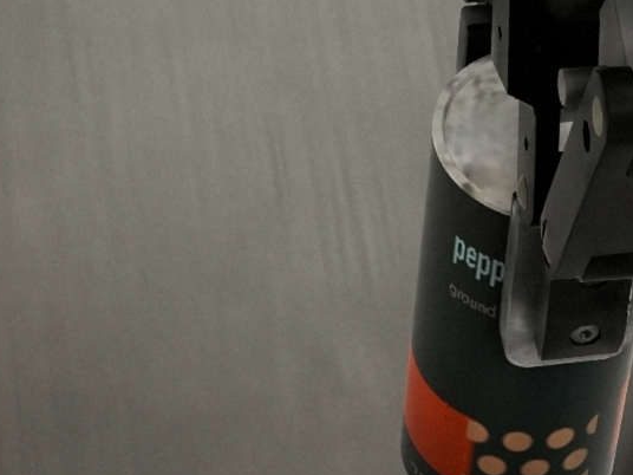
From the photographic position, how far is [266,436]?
0.769 meters

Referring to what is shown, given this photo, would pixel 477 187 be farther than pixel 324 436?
No

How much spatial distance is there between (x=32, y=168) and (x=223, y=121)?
50 mm

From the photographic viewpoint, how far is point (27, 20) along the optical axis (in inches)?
33.65

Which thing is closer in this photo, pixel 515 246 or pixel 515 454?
pixel 515 246

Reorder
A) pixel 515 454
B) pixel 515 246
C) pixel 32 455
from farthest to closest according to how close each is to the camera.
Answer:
pixel 32 455 → pixel 515 454 → pixel 515 246

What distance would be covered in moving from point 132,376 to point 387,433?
61mm

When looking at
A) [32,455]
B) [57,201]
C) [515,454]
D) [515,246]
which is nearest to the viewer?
[515,246]

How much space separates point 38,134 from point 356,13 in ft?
0.297

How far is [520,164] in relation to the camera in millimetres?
534

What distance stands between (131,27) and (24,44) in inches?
1.09

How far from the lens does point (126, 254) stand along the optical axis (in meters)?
0.804

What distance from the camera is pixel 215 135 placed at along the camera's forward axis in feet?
2.724

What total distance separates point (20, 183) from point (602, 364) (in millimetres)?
267

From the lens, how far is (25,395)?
30.49 inches

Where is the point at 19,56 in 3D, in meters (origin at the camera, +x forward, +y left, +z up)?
(0.846, 0.075, 0.046)

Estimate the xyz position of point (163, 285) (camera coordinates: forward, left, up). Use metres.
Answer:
(0.798, 0.036, -0.011)

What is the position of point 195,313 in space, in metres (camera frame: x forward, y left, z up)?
(0.792, 0.029, -0.018)

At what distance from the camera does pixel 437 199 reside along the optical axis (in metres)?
0.564

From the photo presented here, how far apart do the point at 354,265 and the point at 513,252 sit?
258mm

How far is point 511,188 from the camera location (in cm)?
55.4

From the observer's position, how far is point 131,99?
0.837 metres
